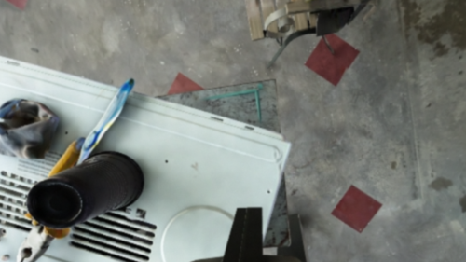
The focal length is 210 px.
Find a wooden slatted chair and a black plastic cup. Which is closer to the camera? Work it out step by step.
Wooden slatted chair: pixel (301, 6), depth ≈ 69.1 cm
Black plastic cup: pixel (106, 172), depth ≈ 22.7 cm
Compare the depths: 22.7 < 69.1
Closer to the camera: black plastic cup
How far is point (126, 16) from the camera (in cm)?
135.2
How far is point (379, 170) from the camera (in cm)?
133.1
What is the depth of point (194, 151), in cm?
27.9
